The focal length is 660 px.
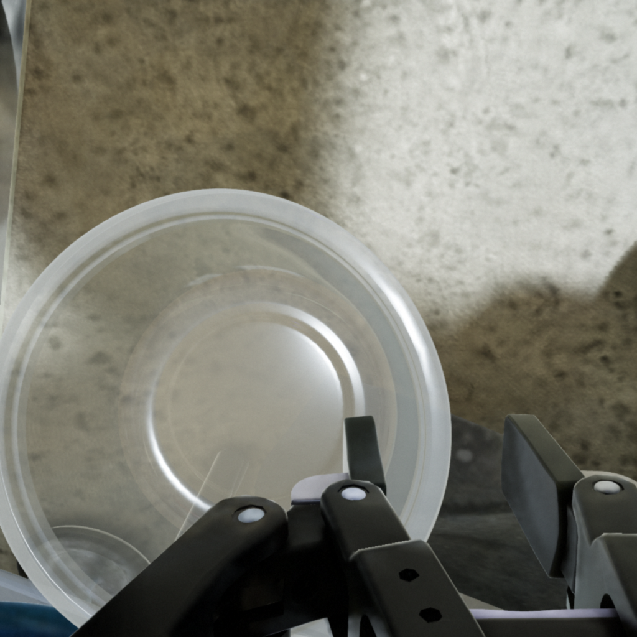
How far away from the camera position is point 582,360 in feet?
0.850

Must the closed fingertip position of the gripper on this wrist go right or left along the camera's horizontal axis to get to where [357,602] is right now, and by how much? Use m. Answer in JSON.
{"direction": "left", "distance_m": 0.023}

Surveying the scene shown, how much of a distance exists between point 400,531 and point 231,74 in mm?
179

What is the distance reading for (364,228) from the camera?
9.85 inches

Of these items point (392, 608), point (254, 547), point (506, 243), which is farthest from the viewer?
point (506, 243)

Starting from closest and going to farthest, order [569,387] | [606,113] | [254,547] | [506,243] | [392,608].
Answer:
[392,608]
[254,547]
[606,113]
[506,243]
[569,387]

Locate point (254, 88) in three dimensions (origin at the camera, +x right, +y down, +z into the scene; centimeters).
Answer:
(-2.3, -8.1, 23.4)

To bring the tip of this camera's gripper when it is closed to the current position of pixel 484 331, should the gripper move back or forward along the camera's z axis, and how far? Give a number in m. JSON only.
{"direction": "forward", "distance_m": 0.092}

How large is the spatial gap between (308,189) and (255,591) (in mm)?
164

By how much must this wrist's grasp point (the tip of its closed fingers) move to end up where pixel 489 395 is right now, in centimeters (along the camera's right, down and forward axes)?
(4.2, -0.2, 10.5)

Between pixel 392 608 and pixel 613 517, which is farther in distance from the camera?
pixel 613 517

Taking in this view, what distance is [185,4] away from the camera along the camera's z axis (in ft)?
0.738

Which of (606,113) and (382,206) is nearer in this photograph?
(606,113)

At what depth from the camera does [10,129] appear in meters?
0.424

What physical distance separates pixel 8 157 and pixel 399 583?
42.9 centimetres

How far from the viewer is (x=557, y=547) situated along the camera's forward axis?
132mm

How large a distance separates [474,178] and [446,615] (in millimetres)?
179

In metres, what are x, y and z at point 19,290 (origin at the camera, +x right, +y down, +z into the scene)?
(-0.132, -0.012, 0.291)

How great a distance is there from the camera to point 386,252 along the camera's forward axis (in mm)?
253

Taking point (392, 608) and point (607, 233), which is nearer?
point (392, 608)

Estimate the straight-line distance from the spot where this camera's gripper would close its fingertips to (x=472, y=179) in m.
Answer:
0.109

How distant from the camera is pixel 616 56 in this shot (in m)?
0.210

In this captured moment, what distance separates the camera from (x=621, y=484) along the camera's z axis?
122 mm

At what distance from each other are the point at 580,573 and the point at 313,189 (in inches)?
6.65

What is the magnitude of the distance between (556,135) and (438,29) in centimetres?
5.3

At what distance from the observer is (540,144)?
0.226m

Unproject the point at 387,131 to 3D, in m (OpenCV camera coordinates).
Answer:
(0.024, -0.066, 0.233)
